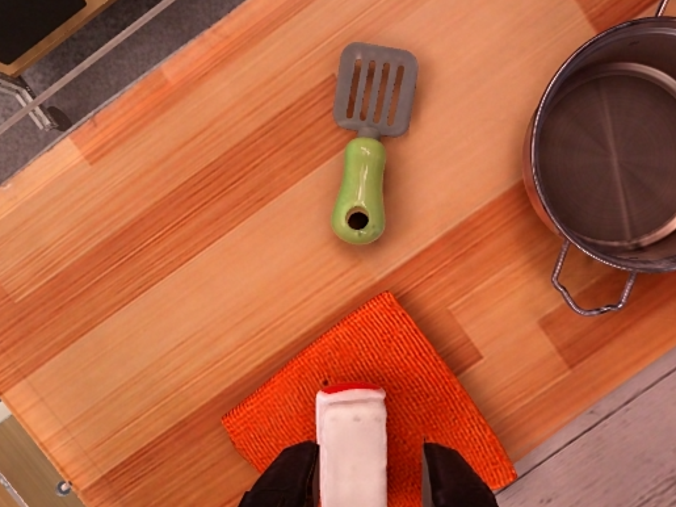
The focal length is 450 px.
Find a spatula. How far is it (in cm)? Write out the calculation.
Position in the image: (368, 163)
Opposite edges: (352, 244), (382, 46)
Size in pixels = sqrt((382 - 352)^2 + (244 - 46)^2) = 200 px
True size: about 8.7 cm
Distance from the camera = focal length * true size / size in pixels = 450 * 8.7 / 200 = 19.6 cm
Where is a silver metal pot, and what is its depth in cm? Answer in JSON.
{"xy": [639, 138], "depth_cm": 20.7}
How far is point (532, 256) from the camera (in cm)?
21.3
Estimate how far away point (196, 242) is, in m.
0.212
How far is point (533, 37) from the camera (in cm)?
20.5
